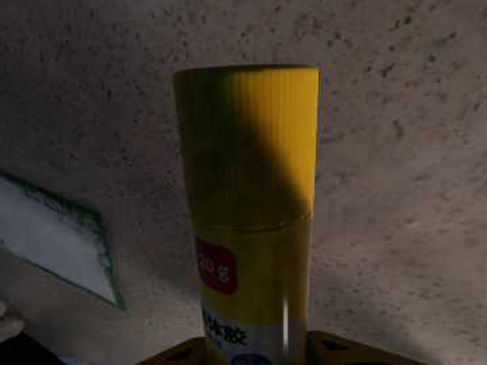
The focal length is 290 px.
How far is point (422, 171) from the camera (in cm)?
12.8
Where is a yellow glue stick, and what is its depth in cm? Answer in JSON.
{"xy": [249, 328], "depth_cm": 5.7}
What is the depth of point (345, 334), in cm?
22.2
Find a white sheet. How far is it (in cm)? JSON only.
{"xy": [44, 234], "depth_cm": 31.2}
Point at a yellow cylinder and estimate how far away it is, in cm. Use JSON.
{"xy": [236, 178], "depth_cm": 4.5}
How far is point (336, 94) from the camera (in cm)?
12.2
